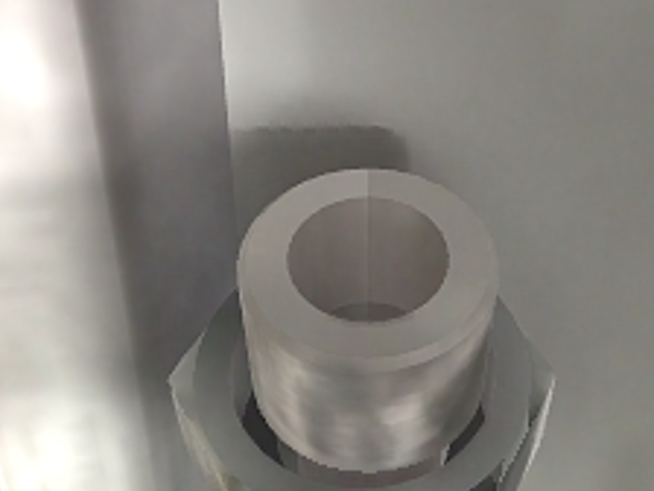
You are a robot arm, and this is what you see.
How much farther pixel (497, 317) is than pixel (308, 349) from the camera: 3.2 cm.
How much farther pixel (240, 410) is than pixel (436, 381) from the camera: 3.6 cm.
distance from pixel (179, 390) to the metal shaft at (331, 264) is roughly 2.6 cm
